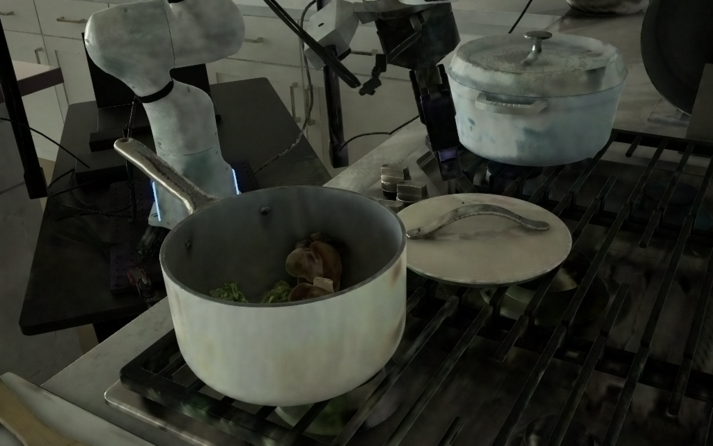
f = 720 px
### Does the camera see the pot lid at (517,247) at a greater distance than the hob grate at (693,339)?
Yes.

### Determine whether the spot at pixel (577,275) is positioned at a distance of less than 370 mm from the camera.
No.

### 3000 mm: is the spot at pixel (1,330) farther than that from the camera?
No.

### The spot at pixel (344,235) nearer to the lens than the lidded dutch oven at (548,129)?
Yes.

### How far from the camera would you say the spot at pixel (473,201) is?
That's 856 mm.

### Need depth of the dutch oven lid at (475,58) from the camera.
That's 1015 mm.

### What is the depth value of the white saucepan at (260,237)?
Roughly 688 mm.

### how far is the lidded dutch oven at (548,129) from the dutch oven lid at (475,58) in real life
Around 167 mm.

